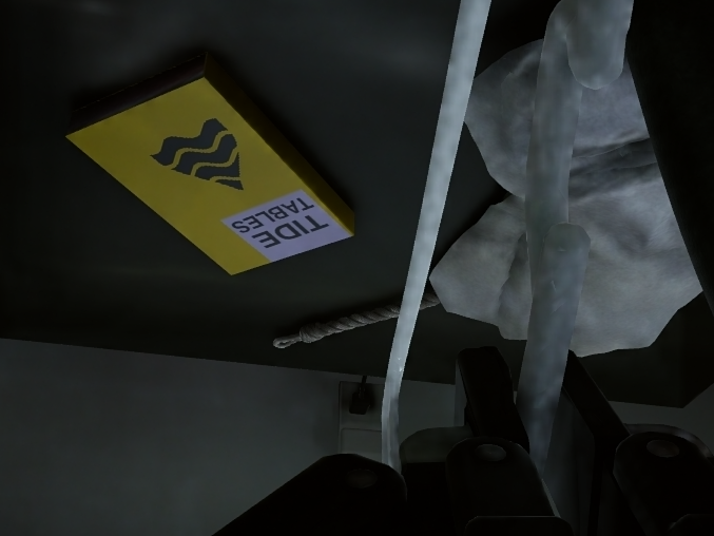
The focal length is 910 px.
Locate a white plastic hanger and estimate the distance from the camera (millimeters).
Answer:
(600, 42), 114 millimeters

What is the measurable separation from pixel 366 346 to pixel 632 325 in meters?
0.241

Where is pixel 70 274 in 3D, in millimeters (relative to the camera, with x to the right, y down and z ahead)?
(-227, 5, 720)

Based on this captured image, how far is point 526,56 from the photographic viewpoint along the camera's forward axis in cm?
48.4

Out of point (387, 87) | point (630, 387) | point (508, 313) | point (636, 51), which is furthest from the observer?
point (630, 387)

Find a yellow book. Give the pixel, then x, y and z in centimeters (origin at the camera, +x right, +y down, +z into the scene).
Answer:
[200,121], at (-9.2, -8.6, 53.6)

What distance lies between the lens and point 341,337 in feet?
2.627

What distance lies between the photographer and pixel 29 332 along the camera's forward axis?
31.52 inches

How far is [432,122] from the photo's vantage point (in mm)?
566

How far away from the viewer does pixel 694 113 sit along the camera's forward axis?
0.926ft

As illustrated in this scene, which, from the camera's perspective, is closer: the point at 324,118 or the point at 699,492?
the point at 699,492

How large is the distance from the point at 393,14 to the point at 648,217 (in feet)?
0.666

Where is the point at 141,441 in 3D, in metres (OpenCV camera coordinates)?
(-0.277, 0.224, 1.174)

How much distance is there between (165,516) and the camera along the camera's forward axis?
1.129m

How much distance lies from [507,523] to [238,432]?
1.136m

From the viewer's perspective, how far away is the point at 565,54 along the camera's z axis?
5.09 inches

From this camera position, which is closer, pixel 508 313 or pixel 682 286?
pixel 682 286

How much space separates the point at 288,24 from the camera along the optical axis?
1.640ft

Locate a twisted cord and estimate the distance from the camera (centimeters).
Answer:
(350, 322), 75.4 centimeters

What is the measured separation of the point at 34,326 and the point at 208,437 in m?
0.445
